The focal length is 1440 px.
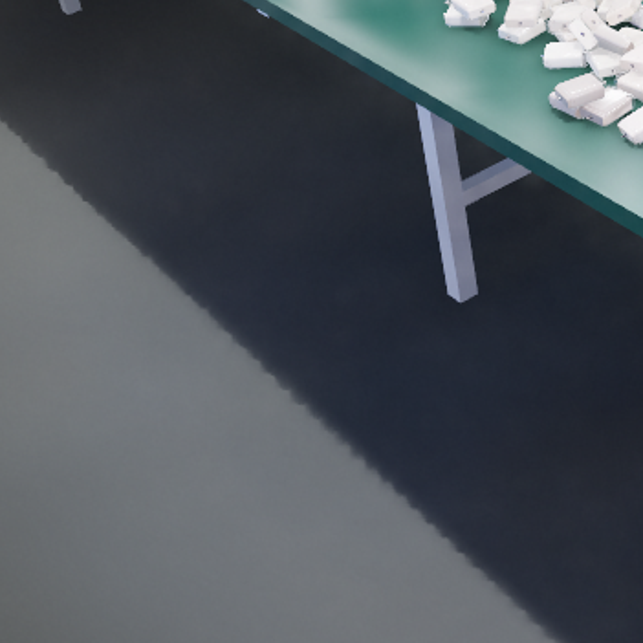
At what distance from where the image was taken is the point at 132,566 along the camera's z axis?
2.26 m

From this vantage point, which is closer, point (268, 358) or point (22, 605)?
point (22, 605)

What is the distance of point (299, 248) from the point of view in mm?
2867

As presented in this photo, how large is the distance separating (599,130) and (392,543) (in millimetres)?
823

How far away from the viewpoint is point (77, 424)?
2.56 meters

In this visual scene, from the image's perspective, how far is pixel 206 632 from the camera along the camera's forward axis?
212.6 cm

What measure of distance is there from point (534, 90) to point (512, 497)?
0.74 meters

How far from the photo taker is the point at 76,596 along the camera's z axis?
2.23 m

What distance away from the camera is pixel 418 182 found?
2980 millimetres

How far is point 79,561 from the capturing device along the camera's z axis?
2.29 m

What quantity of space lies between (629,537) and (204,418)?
78.2 centimetres

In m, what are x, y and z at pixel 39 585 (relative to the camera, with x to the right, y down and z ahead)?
(-0.428, 0.403, 2.269)

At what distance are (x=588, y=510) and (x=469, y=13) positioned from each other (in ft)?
2.57

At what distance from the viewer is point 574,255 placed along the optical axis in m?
2.68

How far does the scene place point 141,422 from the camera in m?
2.53

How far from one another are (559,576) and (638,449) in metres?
0.28

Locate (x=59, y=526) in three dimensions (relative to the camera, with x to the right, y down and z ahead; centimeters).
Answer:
(-41.5, 32.7, 236.4)

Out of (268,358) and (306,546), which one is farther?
(268,358)

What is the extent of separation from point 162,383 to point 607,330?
793 mm

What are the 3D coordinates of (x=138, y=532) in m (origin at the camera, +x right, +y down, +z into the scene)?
(-0.286, 0.331, 2.319)
